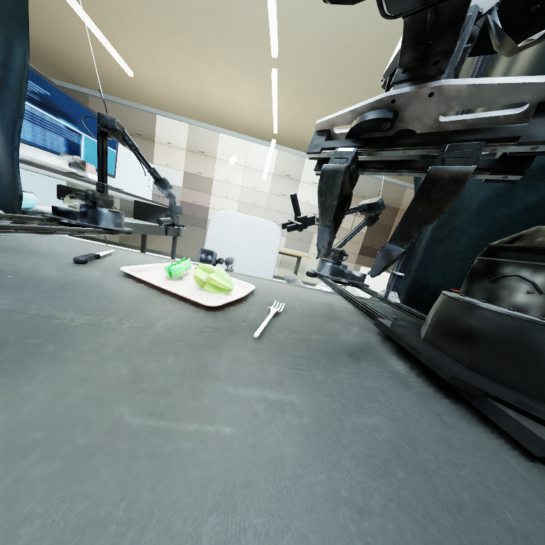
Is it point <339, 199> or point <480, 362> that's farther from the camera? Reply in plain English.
Point <480, 362>, I'd say.
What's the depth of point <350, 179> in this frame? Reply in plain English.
Roughly 0.150 m.
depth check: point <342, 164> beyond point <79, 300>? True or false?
False.
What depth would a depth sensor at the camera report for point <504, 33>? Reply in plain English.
0.096 m.
